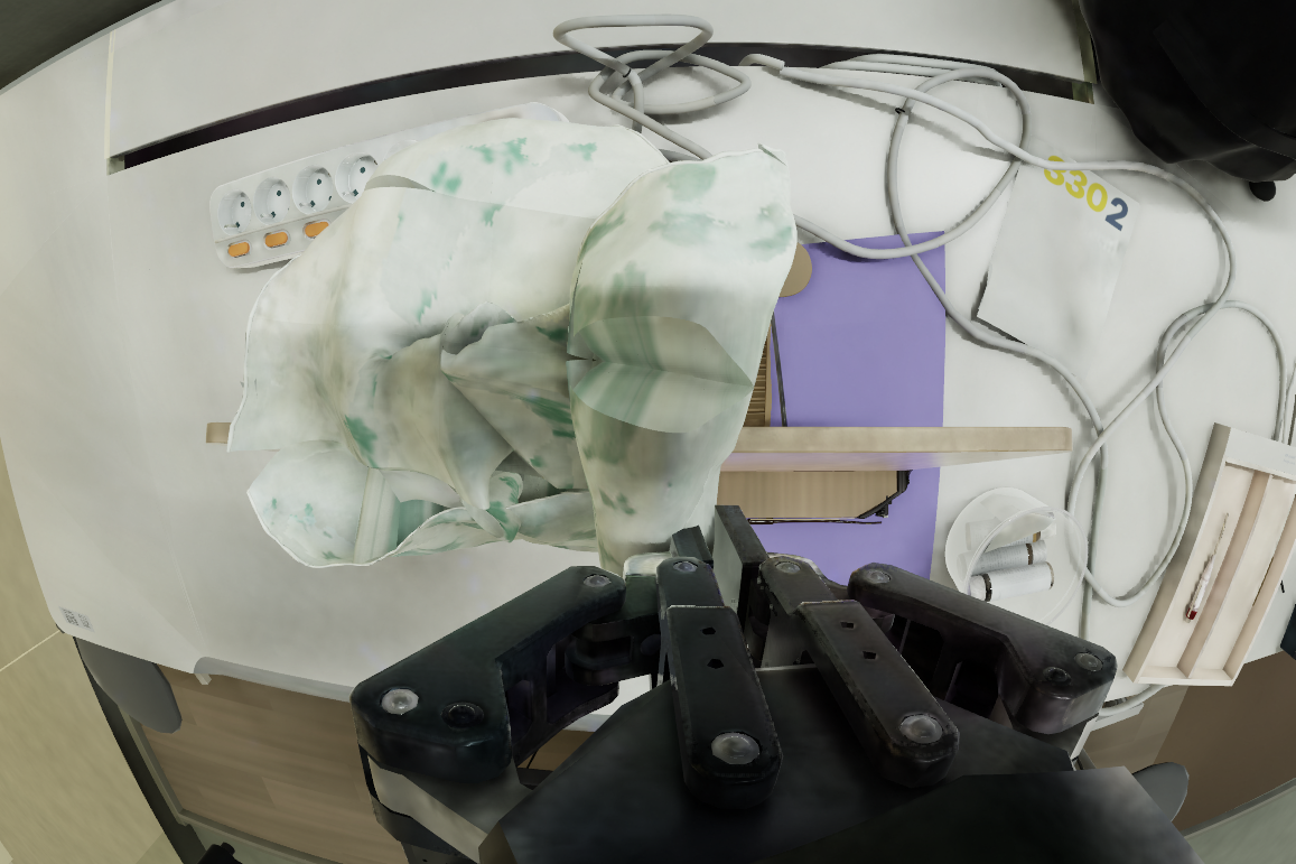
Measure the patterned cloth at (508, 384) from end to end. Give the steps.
True size: about 13.9 cm
Opposite edges: (498, 541), (526, 118)
Size in pixels = sqrt((526 - 498)^2 + (541 - 118)^2) = 424 px
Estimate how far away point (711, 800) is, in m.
0.064
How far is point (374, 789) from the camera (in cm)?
8.4
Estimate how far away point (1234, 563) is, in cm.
39.8
